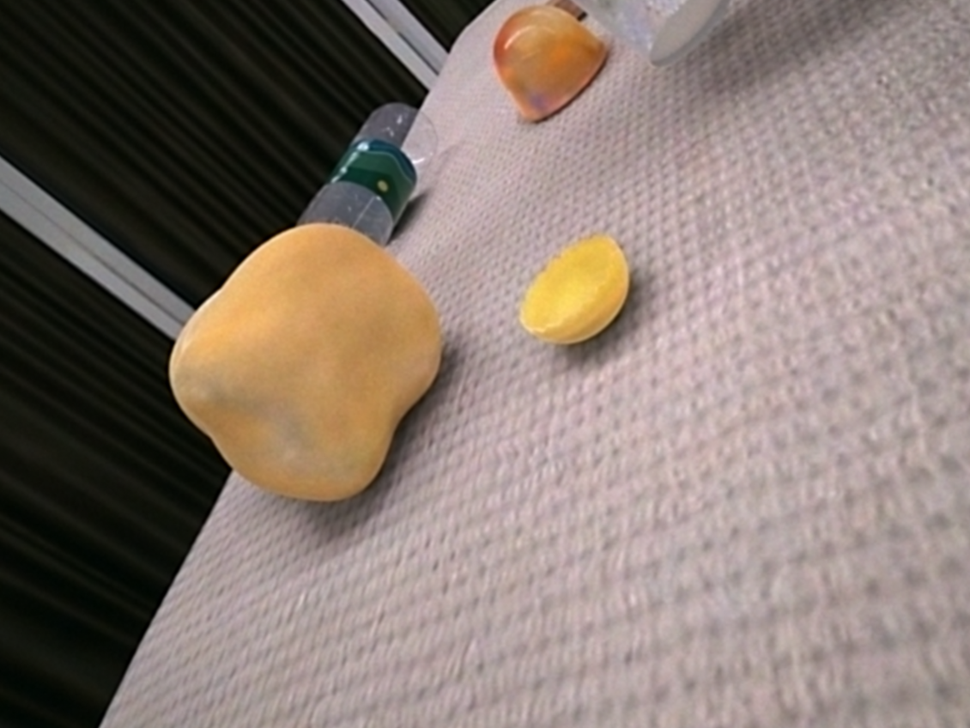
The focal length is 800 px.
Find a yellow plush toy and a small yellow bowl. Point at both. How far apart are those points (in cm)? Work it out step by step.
Yellow plush toy: pixel (327, 300), depth ≈ 33.4 cm
Small yellow bowl: pixel (587, 287), depth ≈ 32.9 cm
Gap in the image plane ≈ 10.8 cm
Depth gap = 33.4 − 32.9 = 0.5 cm
Straight-line distance = √(gap in the image plane² + depth gap²) = √(10.8² + 0.5²) = 10.8 cm
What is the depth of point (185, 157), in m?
0.92
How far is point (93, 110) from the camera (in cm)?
87.5
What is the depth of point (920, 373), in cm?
19.6
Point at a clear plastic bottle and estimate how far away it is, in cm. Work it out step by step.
Location: (386, 179)
Opposite edges: (340, 160), (409, 198)
Apparent size = √((409 − 340)² + (198 − 160)²) = 79 px
True size ≈ 5.9 cm
Distance = focal length × true size / apparent size = 800 × 5.9 / 79 = 59.7 cm
